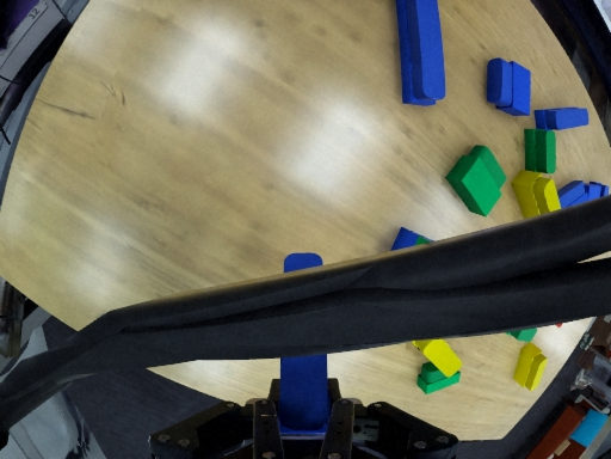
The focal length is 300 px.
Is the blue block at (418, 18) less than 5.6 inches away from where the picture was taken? Nope.
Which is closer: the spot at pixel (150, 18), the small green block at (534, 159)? The spot at pixel (150, 18).
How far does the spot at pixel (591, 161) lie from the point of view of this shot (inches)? Approximately 14.8 inches.
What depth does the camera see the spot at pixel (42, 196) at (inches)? Approximately 9.2 inches.
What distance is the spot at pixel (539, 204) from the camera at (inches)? Approximately 12.1 inches.
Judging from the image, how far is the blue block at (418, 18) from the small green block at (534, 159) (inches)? Approximately 10.0 inches.
